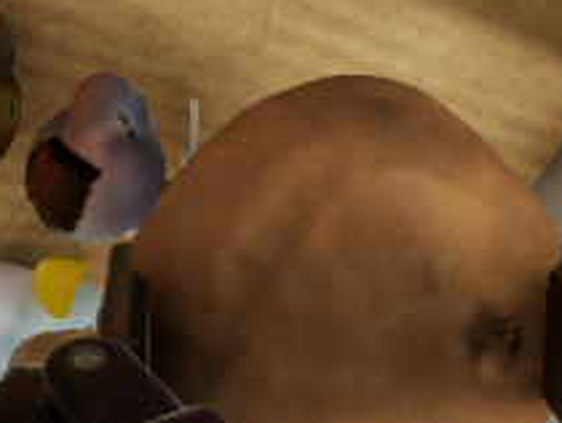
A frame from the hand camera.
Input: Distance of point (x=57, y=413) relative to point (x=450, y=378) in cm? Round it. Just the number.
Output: 7
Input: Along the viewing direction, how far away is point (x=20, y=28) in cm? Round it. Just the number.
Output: 20
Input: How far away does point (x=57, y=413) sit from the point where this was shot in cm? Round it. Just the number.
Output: 11
